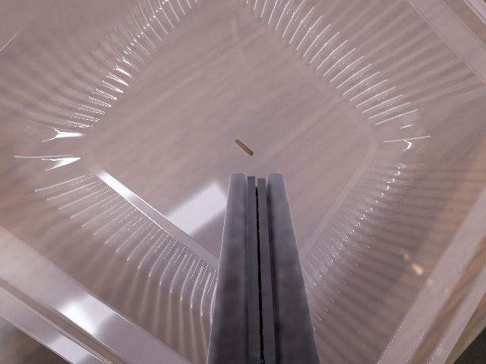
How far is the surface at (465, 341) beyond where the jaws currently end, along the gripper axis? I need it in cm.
1.3 centimetres
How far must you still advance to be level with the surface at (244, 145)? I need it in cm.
4.2 centimetres
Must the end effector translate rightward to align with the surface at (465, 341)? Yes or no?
yes
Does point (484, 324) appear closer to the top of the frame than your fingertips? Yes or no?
no
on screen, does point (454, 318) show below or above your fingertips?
below
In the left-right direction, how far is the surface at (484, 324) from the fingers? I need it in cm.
9.3 centimetres to the right
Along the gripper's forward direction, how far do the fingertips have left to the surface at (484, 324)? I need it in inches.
0.7 inches
